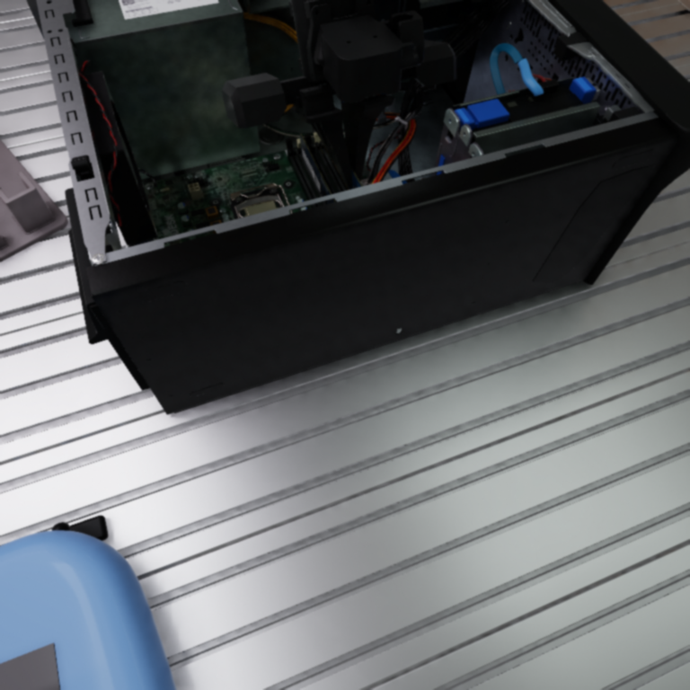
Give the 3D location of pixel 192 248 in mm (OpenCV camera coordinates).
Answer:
(-88, -56, 324)

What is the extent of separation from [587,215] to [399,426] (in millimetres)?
220

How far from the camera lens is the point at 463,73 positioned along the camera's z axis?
0.622 m

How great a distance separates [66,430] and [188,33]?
13.36 inches

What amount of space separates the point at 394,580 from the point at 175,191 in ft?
1.347

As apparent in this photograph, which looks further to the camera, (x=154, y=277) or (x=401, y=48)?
(x=401, y=48)

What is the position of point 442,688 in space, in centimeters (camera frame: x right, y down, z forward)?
(6.5, 23.0, 37.5)

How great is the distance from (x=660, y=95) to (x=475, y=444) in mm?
290

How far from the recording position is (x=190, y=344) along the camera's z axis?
379mm

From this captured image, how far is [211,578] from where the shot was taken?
40.5 cm

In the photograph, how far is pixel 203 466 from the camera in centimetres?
44.5

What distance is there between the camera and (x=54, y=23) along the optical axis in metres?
0.425

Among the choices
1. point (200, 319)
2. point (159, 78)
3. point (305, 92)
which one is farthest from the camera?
point (159, 78)

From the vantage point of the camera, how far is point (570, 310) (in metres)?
0.519

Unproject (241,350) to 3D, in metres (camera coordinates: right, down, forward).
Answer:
(-0.076, 0.004, 0.410)

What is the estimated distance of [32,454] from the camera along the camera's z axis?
43.7 cm

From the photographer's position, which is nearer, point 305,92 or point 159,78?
point 305,92

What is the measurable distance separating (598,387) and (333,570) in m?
0.270

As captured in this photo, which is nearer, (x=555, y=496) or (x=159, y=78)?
(x=555, y=496)

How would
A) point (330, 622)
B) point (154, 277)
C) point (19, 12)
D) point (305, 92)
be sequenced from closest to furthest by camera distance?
point (154, 277) < point (330, 622) < point (305, 92) < point (19, 12)

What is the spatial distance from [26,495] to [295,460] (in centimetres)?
20.3

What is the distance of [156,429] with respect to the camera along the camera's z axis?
449 millimetres

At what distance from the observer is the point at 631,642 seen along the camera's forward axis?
383 millimetres
